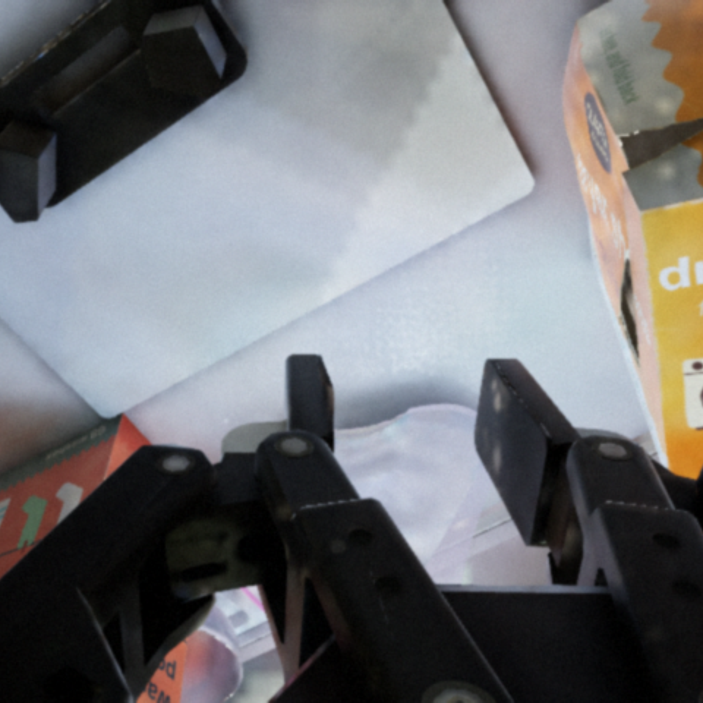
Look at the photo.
Determine the axial distance between the fingertips and the black plastic holder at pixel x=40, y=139. In inches, please. Answer in JSON.

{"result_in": 9.3}

Align with the black plastic holder: left or right? Answer in JSON.

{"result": "left"}

Tell me how much farther the gripper must advance to line up with the spot at pixel x=456, y=235. In inches, please. Answer in JSON.

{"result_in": 10.9}

Is the spot at pixel x=456, y=235 on the left or right of the gripper as seen in the photo? Answer in JSON.

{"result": "right"}

